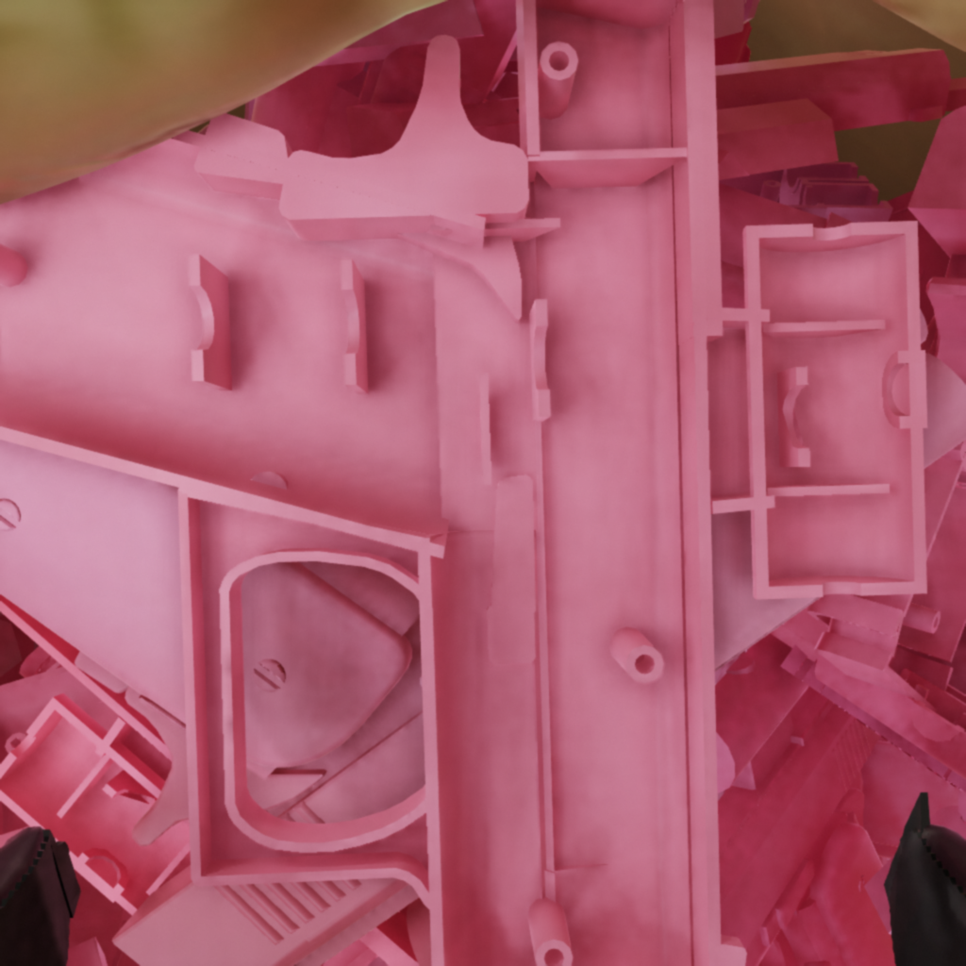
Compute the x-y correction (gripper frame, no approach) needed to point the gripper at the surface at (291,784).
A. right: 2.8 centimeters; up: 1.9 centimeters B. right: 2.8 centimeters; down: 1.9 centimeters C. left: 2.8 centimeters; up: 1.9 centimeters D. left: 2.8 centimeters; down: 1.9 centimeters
D.
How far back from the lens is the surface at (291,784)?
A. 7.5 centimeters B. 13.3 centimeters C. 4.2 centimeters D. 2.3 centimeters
B.
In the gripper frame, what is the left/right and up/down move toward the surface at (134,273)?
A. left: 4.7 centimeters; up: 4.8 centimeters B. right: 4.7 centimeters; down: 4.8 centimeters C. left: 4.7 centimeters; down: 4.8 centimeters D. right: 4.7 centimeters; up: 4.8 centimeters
A.
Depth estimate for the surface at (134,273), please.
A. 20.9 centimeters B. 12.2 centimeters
B.
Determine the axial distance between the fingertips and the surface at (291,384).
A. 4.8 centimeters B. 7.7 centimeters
A.
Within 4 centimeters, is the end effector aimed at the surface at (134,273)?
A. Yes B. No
B.
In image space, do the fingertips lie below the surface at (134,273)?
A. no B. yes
B.
